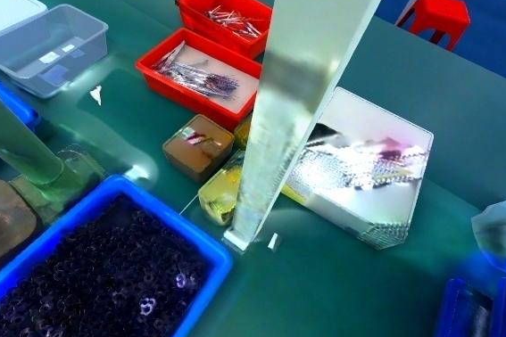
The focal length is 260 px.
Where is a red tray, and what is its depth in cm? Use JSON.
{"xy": [211, 112], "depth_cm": 45.4}
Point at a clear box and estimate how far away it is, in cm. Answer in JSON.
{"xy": [25, 42], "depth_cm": 46.7}
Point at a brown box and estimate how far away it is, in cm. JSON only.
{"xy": [200, 156], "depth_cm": 38.8}
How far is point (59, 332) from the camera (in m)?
0.279
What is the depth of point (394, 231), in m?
0.353
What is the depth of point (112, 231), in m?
0.339
